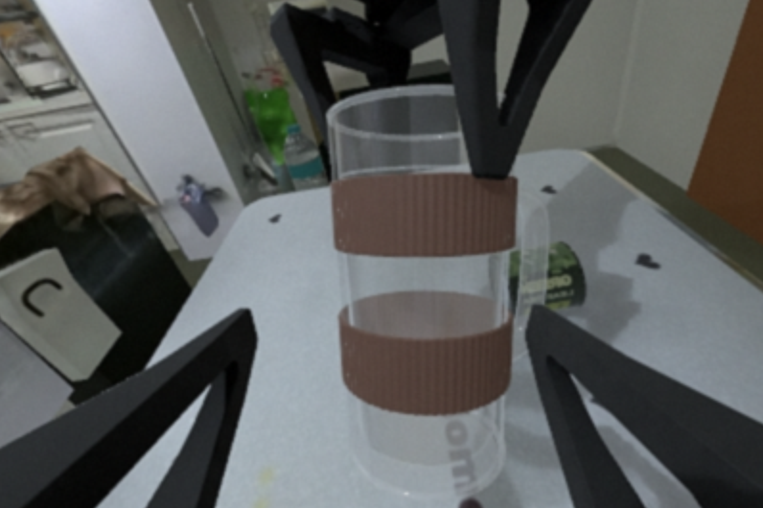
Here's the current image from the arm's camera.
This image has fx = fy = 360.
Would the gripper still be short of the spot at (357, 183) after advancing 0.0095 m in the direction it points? Yes
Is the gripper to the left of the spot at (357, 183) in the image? No
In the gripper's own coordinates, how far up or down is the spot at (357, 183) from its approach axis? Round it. Up: 0.04 m
